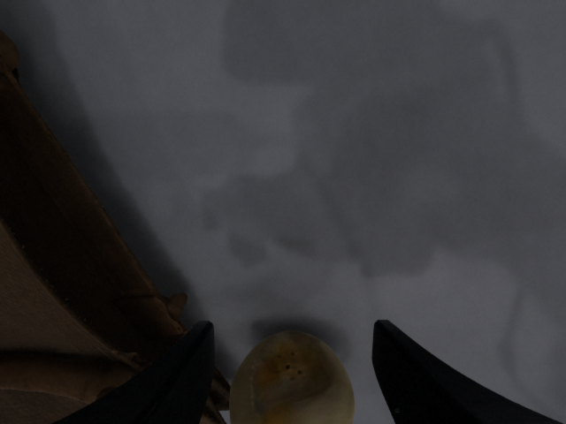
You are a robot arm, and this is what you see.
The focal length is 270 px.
what's the real distance point 458,394 to point 113,238
The distance is about 16.4 cm.
depth from camera for point 200,397
9.5 cm, roughly.
Can you tell how much farther the camera is from point 113,307 than from point 6,259?
Point 113,307 is 6.6 cm farther back.
